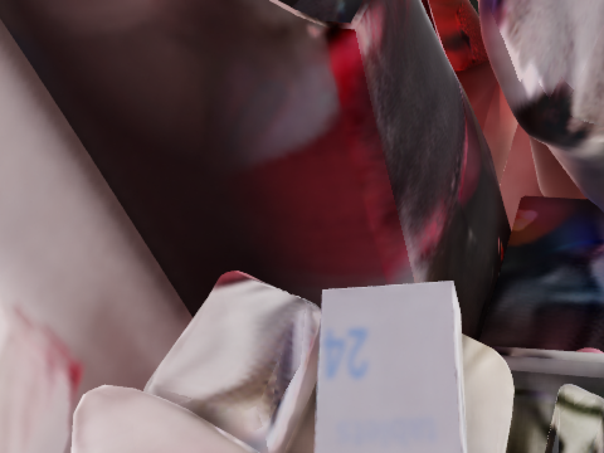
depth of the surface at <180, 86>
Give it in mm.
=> About 335 millimeters.
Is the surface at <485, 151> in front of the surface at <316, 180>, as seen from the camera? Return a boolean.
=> False
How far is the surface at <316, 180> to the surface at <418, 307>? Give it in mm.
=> Looks like 63 millimeters.
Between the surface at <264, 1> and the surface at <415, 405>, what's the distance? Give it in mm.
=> That's roughly 144 millimeters.
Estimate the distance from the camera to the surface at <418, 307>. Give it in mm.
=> It's roughly 341 millimeters from the lens.
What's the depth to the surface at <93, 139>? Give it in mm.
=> It's roughly 386 millimeters from the lens.
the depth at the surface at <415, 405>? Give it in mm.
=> 320 millimeters.
